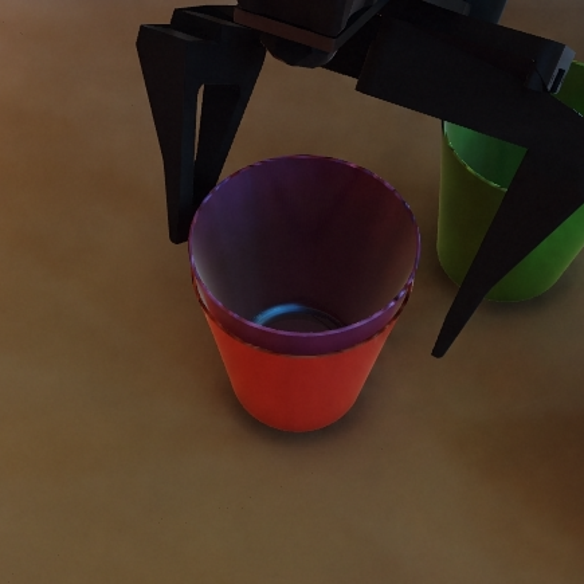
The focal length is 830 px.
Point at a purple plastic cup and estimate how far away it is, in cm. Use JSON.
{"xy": [302, 215], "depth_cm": 32.5}
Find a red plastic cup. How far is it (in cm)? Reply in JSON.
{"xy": [301, 391], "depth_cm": 30.5}
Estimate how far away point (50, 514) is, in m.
0.343
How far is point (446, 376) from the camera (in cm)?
36.0
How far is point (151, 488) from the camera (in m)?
0.345
